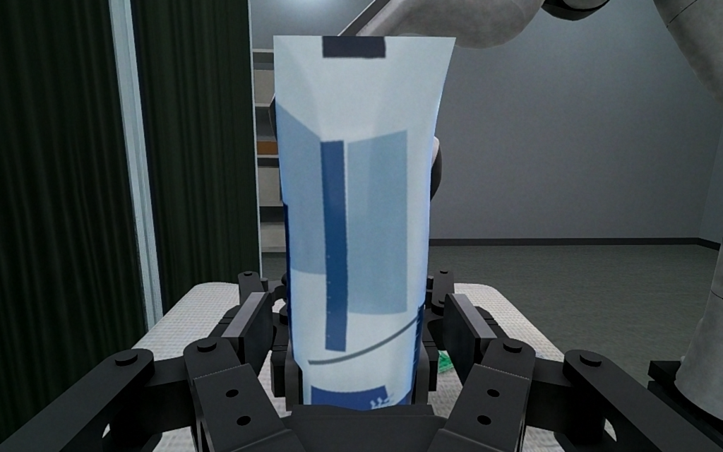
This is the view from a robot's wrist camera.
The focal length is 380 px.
Q1. In this image, is the point at 141,2 over 600 mm away from the camera? Answer yes or no.
A1. Yes.

Q2. The point at 73,162 — depth?
A2. 850 mm.

Q3. I need to know: is the point at 243,321 over 56 mm from the camera? Answer yes or no.
A3. Yes.

Q4. is the point at 261,429 behind the point at 150,186 depth-wise
Answer yes or no.
A4. No.

Q5. I'd like to know the distance between the point at 243,321 and the point at 141,2.
A5. 1192 mm.

Q6. If I'm looking through this camera, how far away is the point at 337,234?
A6. 123 mm.

Q7. what is distance of the point at 376,121 to the camera
A7. 115 mm.

